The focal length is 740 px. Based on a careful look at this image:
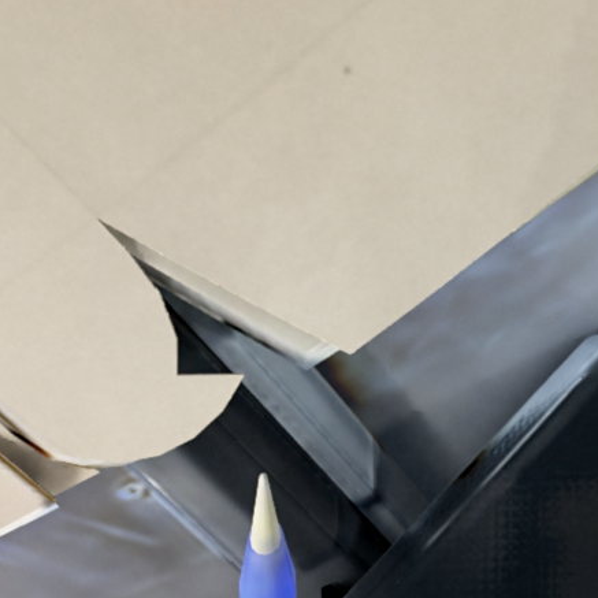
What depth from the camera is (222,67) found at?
0.138 metres

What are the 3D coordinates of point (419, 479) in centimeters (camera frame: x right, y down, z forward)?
(4.5, 6.5, 28.8)

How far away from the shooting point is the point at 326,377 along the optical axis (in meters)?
0.259

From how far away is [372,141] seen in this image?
14.8cm

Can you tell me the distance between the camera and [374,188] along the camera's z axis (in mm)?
153

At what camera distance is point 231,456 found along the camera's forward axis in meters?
0.226

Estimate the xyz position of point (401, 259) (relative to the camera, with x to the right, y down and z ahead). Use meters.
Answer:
(0.023, -0.010, 0.161)

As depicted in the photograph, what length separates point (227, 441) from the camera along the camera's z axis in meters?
0.223

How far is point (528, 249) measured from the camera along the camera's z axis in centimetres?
22.8

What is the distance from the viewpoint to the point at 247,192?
0.493 ft

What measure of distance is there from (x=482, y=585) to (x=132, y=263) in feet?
0.504

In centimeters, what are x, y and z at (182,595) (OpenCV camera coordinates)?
(-3.8, 9.6, 26.2)

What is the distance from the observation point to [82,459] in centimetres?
19.2
